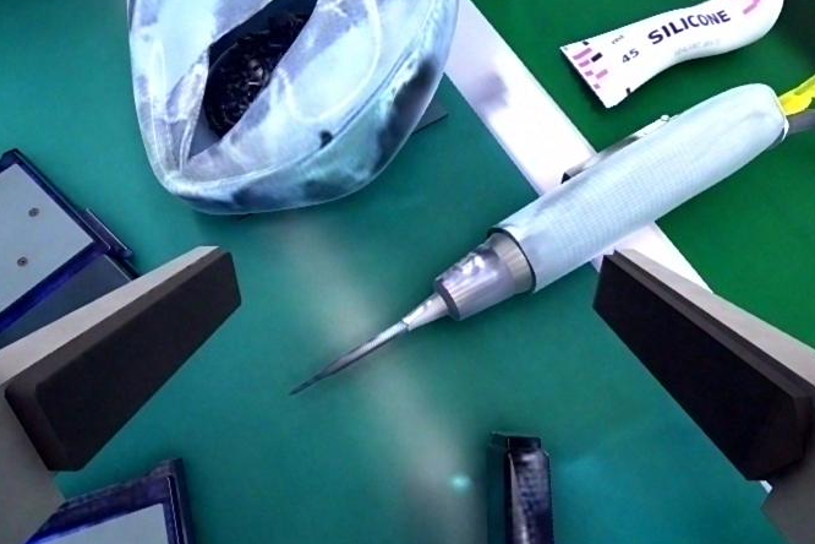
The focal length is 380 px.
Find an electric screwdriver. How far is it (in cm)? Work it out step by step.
Pixel: (616, 204)
Opposite edges: (326, 366), (777, 96)
Size in pixels = sqrt((777 - 326)^2 + (366 - 96)^2) = 526 px
True size ≈ 24.3 cm
Distance from the camera = focal length * true size / size in pixels = 380 * 24.3 / 526 = 17.6 cm
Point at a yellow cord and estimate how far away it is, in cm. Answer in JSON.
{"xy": [794, 98], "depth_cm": 18.4}
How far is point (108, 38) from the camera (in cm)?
20.9
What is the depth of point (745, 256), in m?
0.211
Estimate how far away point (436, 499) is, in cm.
16.0
